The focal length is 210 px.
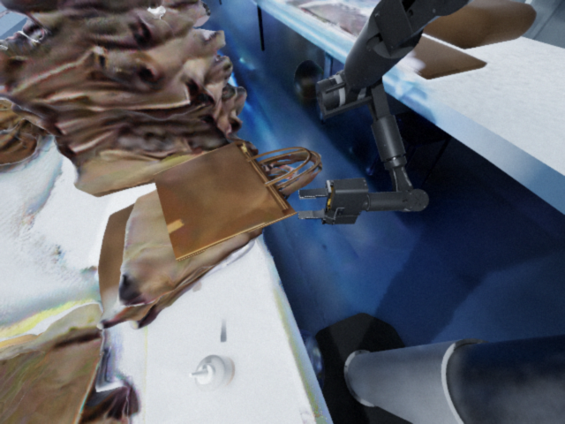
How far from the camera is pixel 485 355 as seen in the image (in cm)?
33.2

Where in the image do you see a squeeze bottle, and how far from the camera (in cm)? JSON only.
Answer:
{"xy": [217, 366], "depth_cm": 38.1}

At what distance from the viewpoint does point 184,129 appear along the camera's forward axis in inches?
29.95

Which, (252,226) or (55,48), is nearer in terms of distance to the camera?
(252,226)

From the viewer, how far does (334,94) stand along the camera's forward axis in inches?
21.13

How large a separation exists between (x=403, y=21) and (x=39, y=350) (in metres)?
0.847

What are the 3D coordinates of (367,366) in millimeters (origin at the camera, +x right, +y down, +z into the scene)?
(314, 567, 774)

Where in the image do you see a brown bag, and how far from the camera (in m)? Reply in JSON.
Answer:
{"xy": [187, 196], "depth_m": 0.541}

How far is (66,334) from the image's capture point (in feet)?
1.523

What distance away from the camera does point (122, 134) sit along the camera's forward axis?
0.754 m

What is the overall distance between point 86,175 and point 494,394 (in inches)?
42.24

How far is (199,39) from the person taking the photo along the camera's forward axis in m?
0.741

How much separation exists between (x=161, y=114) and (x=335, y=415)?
137.6 cm

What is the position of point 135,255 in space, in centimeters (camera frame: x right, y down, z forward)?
(-32.5, 9.7, 46.5)

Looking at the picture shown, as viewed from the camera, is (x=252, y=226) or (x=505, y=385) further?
(x=252, y=226)

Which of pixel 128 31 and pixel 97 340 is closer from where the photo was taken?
pixel 97 340

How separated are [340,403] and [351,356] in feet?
0.638

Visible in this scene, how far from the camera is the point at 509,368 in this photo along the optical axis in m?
0.284

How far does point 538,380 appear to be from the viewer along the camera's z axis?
24.6 centimetres
